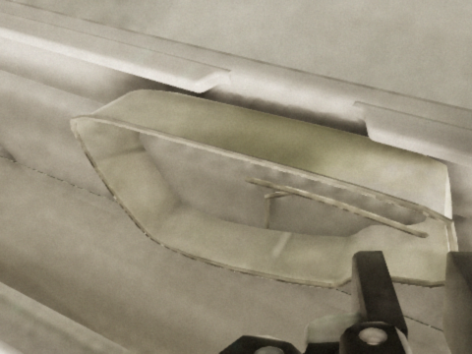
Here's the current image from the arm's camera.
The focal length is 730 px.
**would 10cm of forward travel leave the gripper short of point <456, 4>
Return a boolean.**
True

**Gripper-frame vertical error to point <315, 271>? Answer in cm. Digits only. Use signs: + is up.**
-3.2

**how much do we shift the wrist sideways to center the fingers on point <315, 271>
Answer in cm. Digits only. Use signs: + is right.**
-1.8

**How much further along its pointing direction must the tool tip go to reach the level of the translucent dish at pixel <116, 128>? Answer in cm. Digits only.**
11.1

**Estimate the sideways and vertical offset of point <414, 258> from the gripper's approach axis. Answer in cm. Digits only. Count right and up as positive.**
(1.0, -1.3)

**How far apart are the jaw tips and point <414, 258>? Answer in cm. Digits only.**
5.0

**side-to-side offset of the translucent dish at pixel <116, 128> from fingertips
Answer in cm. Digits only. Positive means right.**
-9.3

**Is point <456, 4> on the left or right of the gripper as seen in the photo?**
right

